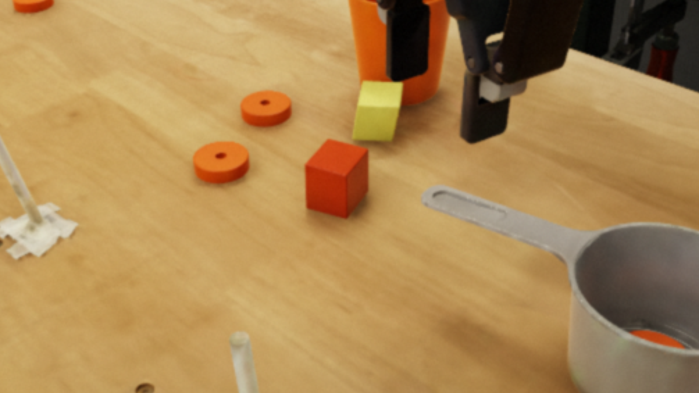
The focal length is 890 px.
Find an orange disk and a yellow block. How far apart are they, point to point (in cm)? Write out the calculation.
Orange disk: pixel (227, 170), depth ≈ 57.1 cm
Yellow block: pixel (371, 122), depth ≈ 60.1 cm
Difference across the image ≈ 10.0 cm
Depth difference = 60.1 - 57.1 = 3.0 cm
Distance = √(difference across the image² + depth difference²) = √(10.0² + 3.0²) = 10.4 cm
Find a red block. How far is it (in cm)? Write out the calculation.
Location: (346, 161)
Edges: (327, 213), (344, 143)
Span in pixels = √((344 - 327)² + (213 - 143)²) = 72 px
Actual span ≈ 4.5 cm
Depth = focal length × actual span / span in pixels = 890 × 4.5 / 72 = 55.6 cm
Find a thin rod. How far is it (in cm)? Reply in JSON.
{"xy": [45, 235], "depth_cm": 53.4}
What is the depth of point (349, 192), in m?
0.529
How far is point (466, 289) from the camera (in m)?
0.480
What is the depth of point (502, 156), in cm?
58.7
